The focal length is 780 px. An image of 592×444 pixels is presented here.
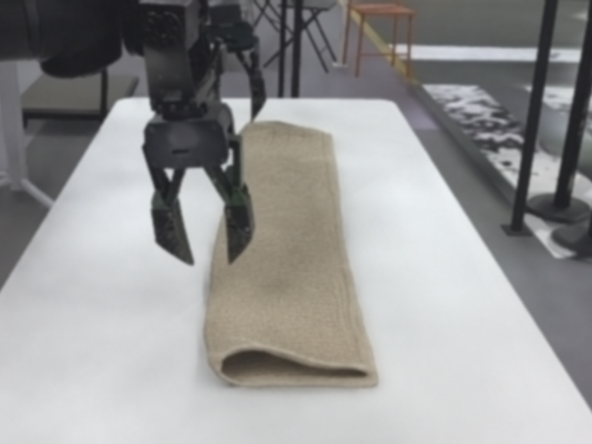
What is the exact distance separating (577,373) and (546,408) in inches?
62.47

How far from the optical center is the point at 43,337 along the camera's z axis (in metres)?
0.802

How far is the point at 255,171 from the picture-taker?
1.242 m

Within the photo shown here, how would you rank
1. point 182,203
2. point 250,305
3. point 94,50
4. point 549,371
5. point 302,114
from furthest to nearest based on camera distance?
1. point 302,114
2. point 182,203
3. point 250,305
4. point 549,371
5. point 94,50

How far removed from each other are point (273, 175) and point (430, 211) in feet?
0.839

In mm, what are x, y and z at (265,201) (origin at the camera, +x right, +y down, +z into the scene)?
(-44, -29, 1125)

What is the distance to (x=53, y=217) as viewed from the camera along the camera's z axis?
1.084 meters

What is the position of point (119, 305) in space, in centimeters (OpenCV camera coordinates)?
(-19.4, 9.2, 86.3)

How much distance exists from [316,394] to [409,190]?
1.796 feet

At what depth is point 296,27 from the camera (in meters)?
2.558

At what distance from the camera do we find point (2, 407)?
69.7 cm

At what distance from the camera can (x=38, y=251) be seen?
984 millimetres

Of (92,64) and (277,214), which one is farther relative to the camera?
(277,214)

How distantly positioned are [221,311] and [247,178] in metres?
0.405

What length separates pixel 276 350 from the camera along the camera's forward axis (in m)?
0.718

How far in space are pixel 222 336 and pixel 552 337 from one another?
1.793 metres

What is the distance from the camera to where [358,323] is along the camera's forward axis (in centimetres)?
82.3

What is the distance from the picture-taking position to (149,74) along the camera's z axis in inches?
27.21

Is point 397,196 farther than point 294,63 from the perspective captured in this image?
No

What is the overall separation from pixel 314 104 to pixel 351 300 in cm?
86.3

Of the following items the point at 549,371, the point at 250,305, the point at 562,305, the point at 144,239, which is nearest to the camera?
the point at 549,371

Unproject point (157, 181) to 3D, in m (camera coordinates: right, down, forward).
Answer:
(-0.138, -0.041, 0.780)

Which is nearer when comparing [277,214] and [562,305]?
[277,214]
